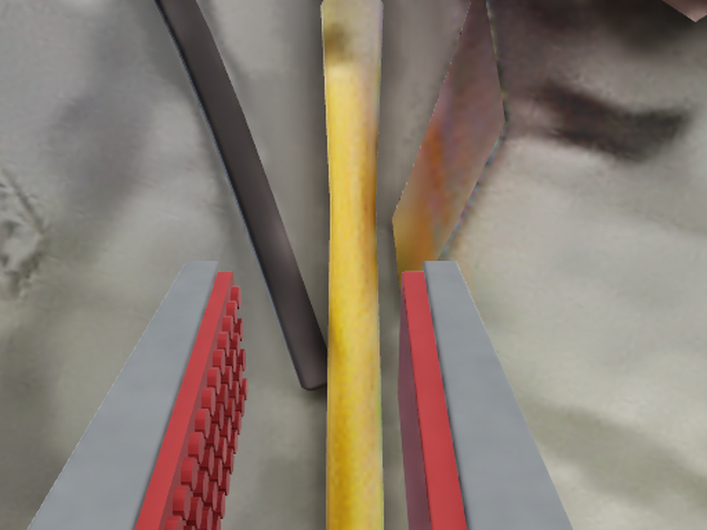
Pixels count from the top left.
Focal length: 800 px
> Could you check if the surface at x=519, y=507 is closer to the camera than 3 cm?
no
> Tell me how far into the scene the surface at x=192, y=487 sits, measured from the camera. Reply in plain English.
From the viewpoint of this photo, the surface at x=192, y=487 is 7.7 cm away.
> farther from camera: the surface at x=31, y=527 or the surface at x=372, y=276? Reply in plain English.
In this photo, of the surface at x=31, y=527 and the surface at x=372, y=276, the more distant one is the surface at x=372, y=276.
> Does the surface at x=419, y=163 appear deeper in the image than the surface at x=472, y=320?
yes
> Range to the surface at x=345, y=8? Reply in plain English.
The camera depth at the surface at x=345, y=8 is 13.3 cm.
